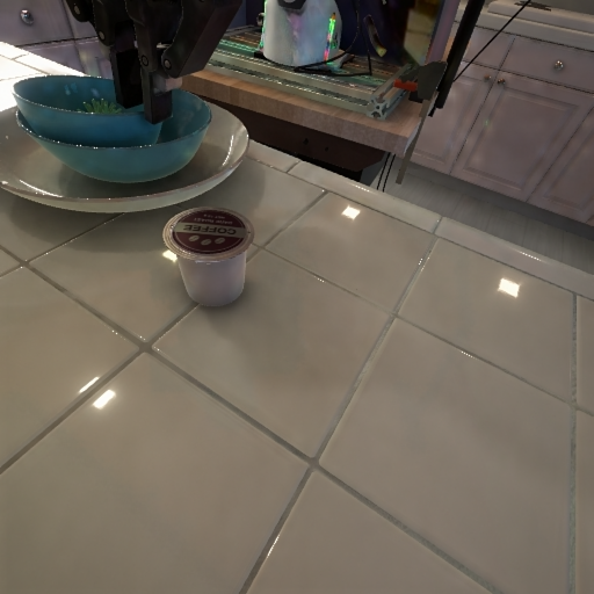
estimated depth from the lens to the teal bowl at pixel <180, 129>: 0.325 meters
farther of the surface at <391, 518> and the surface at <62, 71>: the surface at <62, 71>
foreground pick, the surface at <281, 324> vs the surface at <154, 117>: the surface at <281, 324>
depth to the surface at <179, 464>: 0.147 meters
